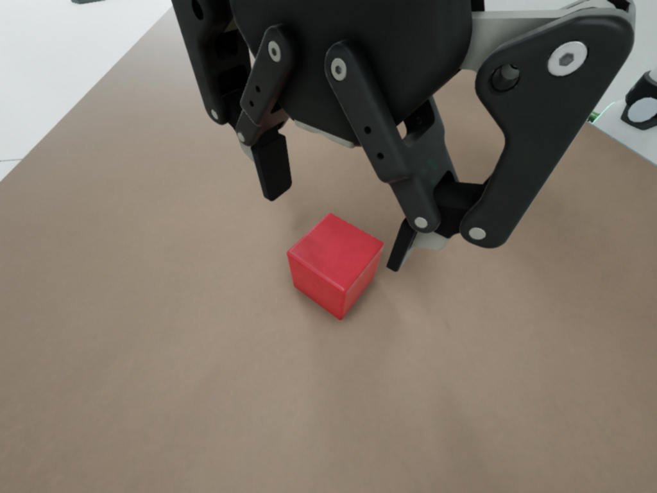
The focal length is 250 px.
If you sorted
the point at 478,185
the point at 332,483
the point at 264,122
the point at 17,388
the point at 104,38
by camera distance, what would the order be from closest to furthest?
the point at 478,185
the point at 264,122
the point at 332,483
the point at 17,388
the point at 104,38

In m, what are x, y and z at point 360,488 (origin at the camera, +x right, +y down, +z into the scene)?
(0.018, 0.132, 0.135)

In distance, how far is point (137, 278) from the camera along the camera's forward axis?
213 mm

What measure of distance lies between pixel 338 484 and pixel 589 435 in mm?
153

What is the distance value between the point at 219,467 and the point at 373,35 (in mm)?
208

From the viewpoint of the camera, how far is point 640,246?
23.7 cm

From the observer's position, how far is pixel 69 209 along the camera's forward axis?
262mm

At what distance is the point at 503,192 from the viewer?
0.226 feet

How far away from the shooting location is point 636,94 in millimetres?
393

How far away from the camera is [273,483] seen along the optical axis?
0.136 meters

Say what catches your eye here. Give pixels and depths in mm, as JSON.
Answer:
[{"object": "red block", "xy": [314, 260], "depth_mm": 165}]

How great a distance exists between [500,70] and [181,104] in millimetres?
489

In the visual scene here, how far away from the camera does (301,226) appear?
0.817ft

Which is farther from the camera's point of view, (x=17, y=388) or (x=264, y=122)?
(x=17, y=388)

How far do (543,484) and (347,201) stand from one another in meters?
0.246

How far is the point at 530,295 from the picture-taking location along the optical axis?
0.672 feet

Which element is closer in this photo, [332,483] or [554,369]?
[332,483]

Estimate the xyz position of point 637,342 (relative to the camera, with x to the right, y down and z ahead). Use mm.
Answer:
(227, 70, 183)
